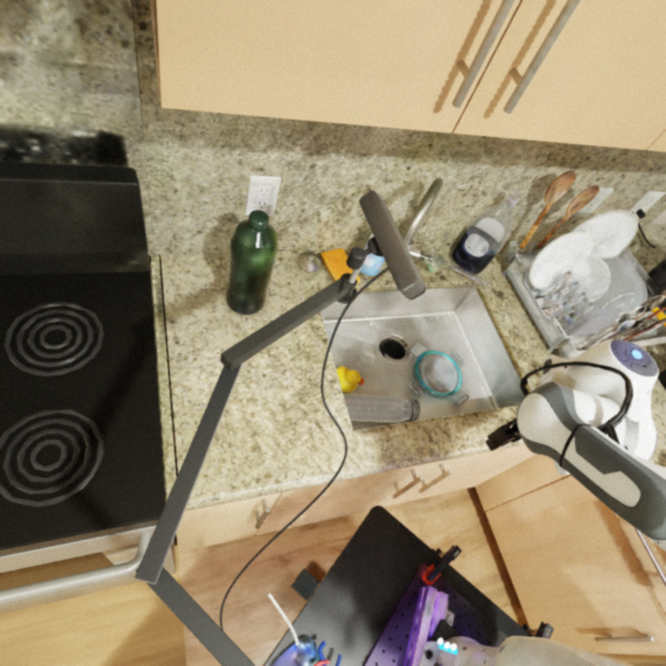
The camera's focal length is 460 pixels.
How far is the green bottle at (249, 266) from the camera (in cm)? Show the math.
True size ≈ 9.4 cm
Opposite edges: (229, 262), (272, 272)
Apparent size = √((272 − 229)² + (272 − 262)²) = 44 px
Distance from the camera = focal length × true size / apparent size = 460 × 9.4 / 44 = 98.3 cm
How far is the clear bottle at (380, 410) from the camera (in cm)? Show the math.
True size ≈ 6.9 cm
Opposite edges: (380, 422), (382, 395)
Apparent size = √((382 − 380)² + (422 − 395)²) = 27 px
Distance from the camera = focal length × true size / apparent size = 460 × 6.9 / 27 = 117.6 cm
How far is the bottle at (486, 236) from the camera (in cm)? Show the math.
True size ≈ 11.0 cm
Opposite edges: (469, 225), (502, 247)
Apparent size = √((502 − 469)² + (247 − 225)²) = 40 px
Distance from the camera = focal length × true size / apparent size = 460 × 11.0 / 40 = 126.5 cm
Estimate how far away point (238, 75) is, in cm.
52.2
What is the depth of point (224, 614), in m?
1.50
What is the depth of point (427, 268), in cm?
133.7
